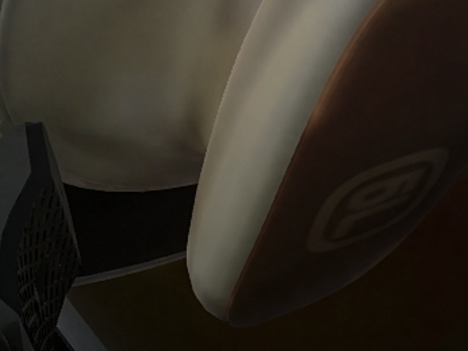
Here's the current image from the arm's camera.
[request] I need to line up with the surface at [456, 317]. How far sideways? Spell it out.
[reply] Right by seven centimetres.
[request] Tell me the distance from the viewpoint to the surface at [456, 317]. Spell it out.
[reply] Thirty-nine centimetres.
